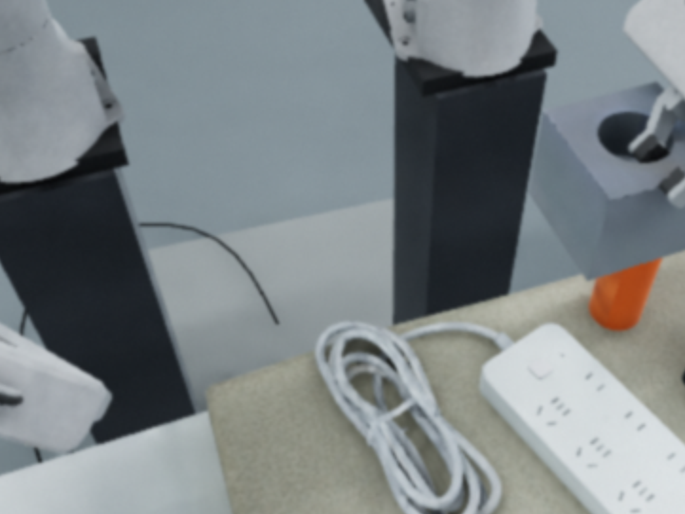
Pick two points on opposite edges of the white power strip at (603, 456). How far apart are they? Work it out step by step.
Actual size ≈ 8.6 cm
Opposite edges: (570, 491), (649, 411)
Apparent size = √((649 - 570)² + (491 - 411)²) = 112 px
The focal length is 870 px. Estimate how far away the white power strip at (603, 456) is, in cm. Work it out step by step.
Depth = focal length · actual size / apparent size = 870 · 8.6 / 112 = 66.8 cm
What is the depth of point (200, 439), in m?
0.70
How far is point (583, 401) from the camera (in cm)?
66.1
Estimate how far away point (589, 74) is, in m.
2.25
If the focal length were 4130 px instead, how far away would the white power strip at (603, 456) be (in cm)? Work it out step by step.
Depth = focal length · actual size / apparent size = 4130 · 8.6 / 112 = 317.1 cm
